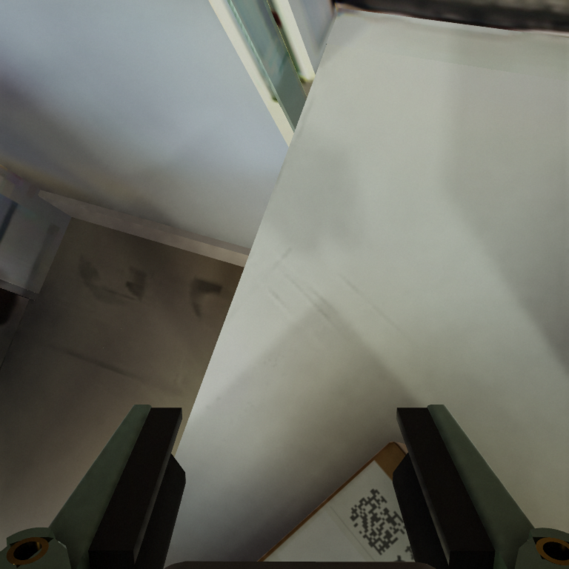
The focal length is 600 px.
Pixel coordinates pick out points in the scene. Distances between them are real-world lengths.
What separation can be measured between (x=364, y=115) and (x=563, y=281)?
4.66 inches

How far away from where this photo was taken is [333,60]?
0.300 metres

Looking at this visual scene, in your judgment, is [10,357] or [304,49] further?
[10,357]

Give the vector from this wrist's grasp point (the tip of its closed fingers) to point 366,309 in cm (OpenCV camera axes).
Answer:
(3.5, -2.8, 11.0)

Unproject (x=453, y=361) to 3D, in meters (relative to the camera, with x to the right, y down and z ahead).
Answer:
(0.070, 0.032, 0.249)

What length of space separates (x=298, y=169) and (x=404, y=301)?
8.3 cm

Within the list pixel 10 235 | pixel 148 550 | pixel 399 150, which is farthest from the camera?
pixel 10 235

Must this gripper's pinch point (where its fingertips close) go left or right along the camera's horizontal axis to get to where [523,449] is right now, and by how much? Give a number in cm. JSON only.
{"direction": "right", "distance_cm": 9.2}

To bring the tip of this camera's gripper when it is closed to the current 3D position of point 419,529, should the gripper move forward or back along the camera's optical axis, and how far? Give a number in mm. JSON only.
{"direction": "back", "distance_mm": 26}

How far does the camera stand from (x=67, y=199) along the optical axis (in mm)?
1093

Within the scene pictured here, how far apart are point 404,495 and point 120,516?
0.220 feet

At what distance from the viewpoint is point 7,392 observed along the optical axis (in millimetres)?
1148

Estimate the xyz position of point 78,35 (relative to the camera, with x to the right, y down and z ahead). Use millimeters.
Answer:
(-156, -188, 453)

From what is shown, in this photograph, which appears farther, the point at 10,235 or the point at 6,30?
the point at 10,235

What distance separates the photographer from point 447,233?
0.263 meters

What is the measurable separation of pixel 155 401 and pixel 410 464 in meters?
0.974

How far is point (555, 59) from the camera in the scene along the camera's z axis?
0.891 ft

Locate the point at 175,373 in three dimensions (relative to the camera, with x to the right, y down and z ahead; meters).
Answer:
(-0.196, 0.159, 1.074)

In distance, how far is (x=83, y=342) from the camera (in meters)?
1.135

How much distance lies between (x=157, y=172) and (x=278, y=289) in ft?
1.654

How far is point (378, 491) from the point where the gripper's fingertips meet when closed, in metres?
0.046

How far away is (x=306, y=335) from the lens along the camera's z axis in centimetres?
26.7

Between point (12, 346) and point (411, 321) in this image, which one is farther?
point (12, 346)

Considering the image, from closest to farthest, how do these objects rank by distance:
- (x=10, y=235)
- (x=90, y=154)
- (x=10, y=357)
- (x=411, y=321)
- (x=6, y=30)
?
(x=411, y=321), (x=6, y=30), (x=90, y=154), (x=10, y=235), (x=10, y=357)

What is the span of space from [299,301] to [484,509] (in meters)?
0.169

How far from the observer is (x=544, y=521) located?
0.742ft

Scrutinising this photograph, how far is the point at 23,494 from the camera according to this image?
108.6 centimetres
